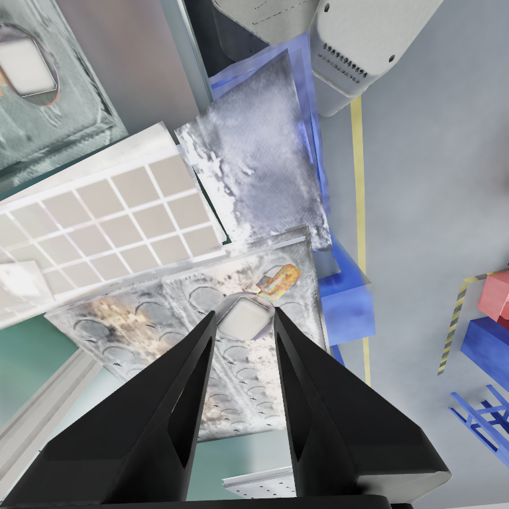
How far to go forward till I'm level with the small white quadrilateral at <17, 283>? 62 mm.
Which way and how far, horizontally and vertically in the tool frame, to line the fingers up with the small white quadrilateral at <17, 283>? 231 mm to the left, then 14 mm down.
